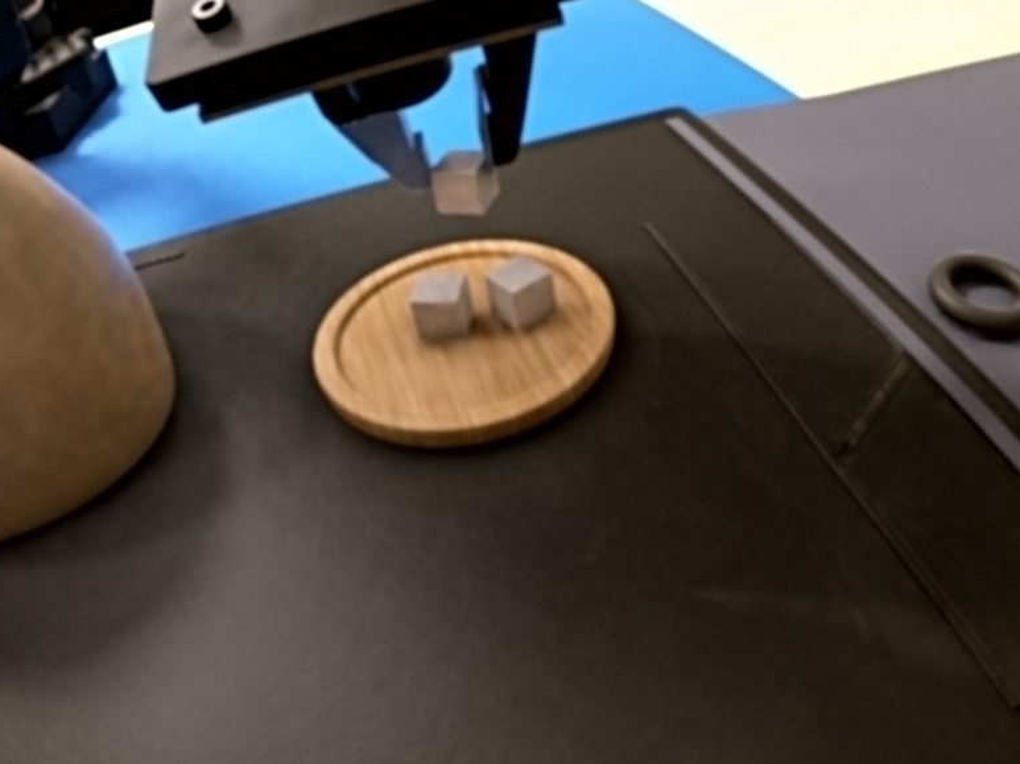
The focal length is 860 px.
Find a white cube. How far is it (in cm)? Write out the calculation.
Pixel: (433, 300)
Endpoints: (441, 273), (441, 339)
Size in the image = 339 - 273 = 66 px
Physical size ≈ 1.3 cm
Distance = focal length × physical size / size in the image = 860 × 1.3 / 66 = 16.9 cm
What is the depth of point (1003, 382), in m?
0.132
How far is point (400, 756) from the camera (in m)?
0.105
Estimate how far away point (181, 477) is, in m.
0.161
